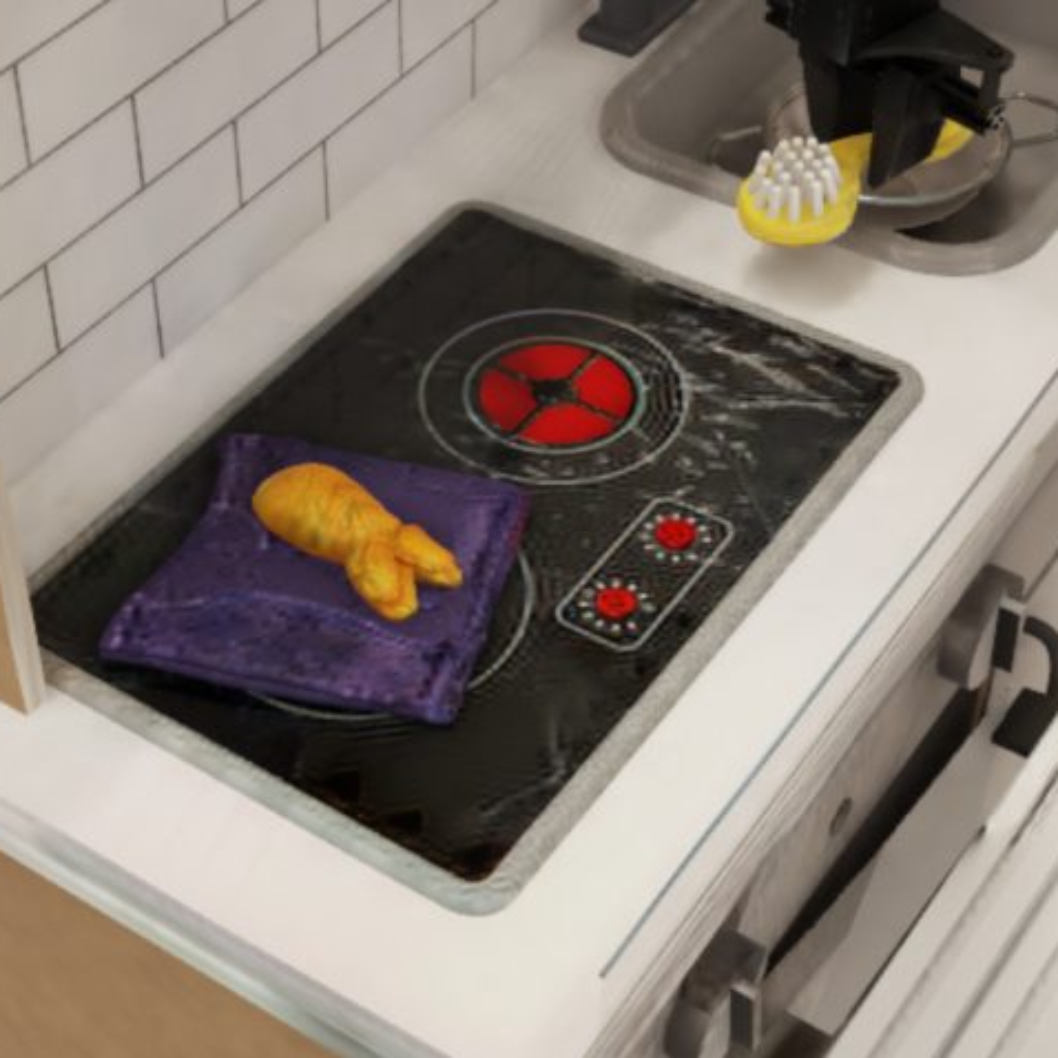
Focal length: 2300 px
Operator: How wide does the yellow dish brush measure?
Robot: 4.2 cm
